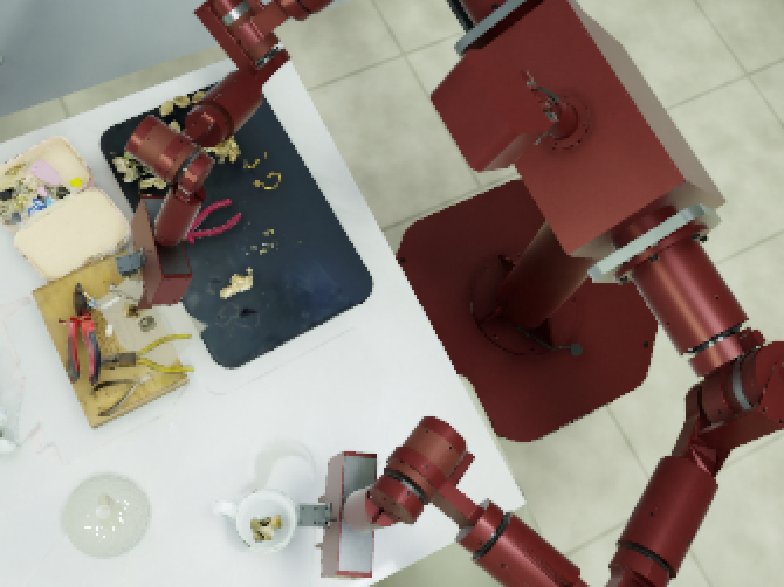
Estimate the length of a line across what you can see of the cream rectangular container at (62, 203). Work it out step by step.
Actual span: about 15.2 cm
Edge pixels: (14, 236), (93, 183)
Span in pixels = sqrt((93 - 14)^2 + (236 - 183)^2) = 95 px
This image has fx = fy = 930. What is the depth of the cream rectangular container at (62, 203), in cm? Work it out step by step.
Distance from the camera = focal length * actual span / span in pixels = 930 * 15.2 / 95 = 148.8 cm
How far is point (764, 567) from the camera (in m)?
2.189
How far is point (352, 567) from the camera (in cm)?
106.7
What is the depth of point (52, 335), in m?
1.429
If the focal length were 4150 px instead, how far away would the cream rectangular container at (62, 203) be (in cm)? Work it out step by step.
Distance from the camera = focal length * actual span / span in pixels = 4150 * 15.2 / 95 = 664.0 cm
